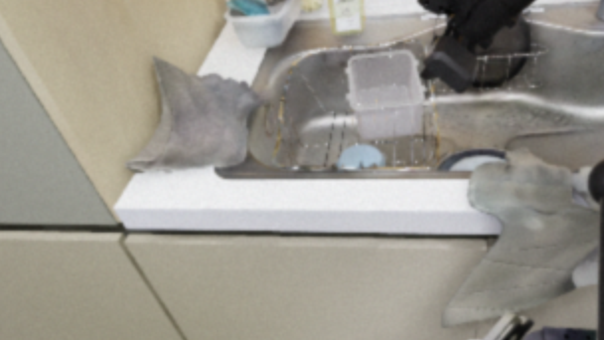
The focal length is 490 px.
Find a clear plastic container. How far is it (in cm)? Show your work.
Position in the image: (392, 126)
Opposite edges: (349, 99), (426, 90)
Apparent size = sqrt((426 - 349)^2 + (99 - 90)^2) = 78 px
Actual size ≈ 14.6 cm
Distance = focal length * actual size / apparent size = 490 * 14.6 / 78 = 91.7 cm
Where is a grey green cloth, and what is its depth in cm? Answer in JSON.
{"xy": [561, 225], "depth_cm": 56.3}
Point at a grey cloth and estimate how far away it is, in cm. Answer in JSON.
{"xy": [183, 138], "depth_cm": 77.7}
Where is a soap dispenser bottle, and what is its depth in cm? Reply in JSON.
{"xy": [342, 12], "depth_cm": 93.3}
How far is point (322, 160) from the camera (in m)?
0.998
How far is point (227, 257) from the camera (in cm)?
75.1
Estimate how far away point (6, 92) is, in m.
0.575
